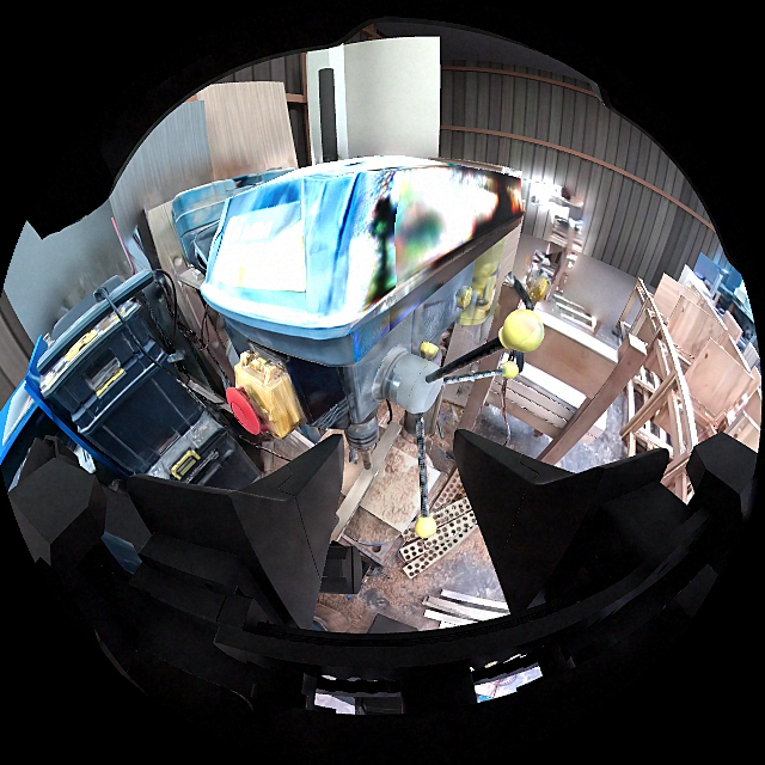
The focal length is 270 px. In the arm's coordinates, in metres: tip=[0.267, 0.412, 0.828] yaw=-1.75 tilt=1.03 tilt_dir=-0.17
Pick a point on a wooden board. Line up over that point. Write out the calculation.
Wooden board: at (393, 491)
Spot straight below the gripper: (389, 567)
Error right in the picture: about 0.010 m
Error up in the picture: about 0.122 m
Picture right, in the arm's axes = (cos(yaw), sin(yaw)) = (cos(-1.75), sin(-1.75)) = (-0.178, -0.984)
Picture up, in the arm's axes = (-sin(yaw), cos(yaw)) = (0.984, -0.178)
Move = error right * picture right + error up * picture up = 0.010 * (-0.178, -0.984) + 0.122 * (0.984, -0.178) = (0.118, -0.032) m
New position = tip + move = (0.267, 0.412) + (0.118, -0.032) = (0.385, 0.380) m
Distance to move = sqrt(0.118^2 + (-0.032)^2) = 0.122 m
Lined up to begin with (within 0.02 m)? 0.122 >= 0.02, so no
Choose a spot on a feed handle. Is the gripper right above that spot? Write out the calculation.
Feed handle: at (514, 329)
Spot straight below the gripper: (389, 567)
Error right in the picture: about 0.069 m
Error up in the picture: about 0.057 m
Picture right, in the arm's axes = (cos(yaw), sin(yaw)) = (cos(-1.75), sin(-1.75)) = (-0.178, -0.984)
Picture up, in the arm's axes = (-sin(yaw), cos(yaw)) = (0.984, -0.178)
Move = error right * picture right + error up * picture up = 0.069 * (-0.178, -0.984) + 0.057 * (0.984, -0.178) = (0.044, -0.078) m
New position = tip + move = (0.267, 0.412) + (0.044, -0.078) = (0.311, 0.334) m
Distance to move = sqrt(0.044^2 + (-0.078)^2) = 0.090 m
Lined up (within 0.02 m)? 0.090 >= 0.02, so no
